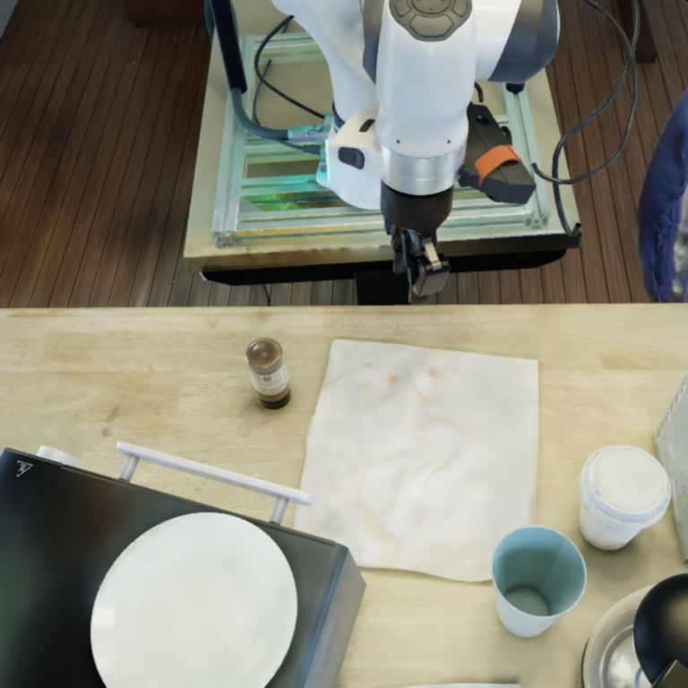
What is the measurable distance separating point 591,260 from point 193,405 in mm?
1542

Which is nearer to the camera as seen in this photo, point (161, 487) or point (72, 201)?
point (161, 487)

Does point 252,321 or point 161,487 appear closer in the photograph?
point 161,487

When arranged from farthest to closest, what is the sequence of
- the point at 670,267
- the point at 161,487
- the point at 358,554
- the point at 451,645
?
the point at 670,267 > the point at 161,487 > the point at 358,554 > the point at 451,645

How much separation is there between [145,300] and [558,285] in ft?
3.756

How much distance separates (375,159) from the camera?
0.785 meters

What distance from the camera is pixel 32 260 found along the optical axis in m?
2.425

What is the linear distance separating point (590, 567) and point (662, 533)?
0.093 metres

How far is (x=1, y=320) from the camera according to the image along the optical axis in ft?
3.811

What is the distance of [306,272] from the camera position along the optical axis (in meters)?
1.336

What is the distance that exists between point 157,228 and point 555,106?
132.4cm

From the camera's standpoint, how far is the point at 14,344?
113.3 centimetres

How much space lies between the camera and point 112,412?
106.1 centimetres

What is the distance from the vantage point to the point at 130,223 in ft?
8.144

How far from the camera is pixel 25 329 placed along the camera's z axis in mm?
1146

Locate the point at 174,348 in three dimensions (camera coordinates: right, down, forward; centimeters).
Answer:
(-22.9, 0.7, 111.0)

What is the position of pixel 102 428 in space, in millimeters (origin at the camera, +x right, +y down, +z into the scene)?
(-308, 108, 1048)

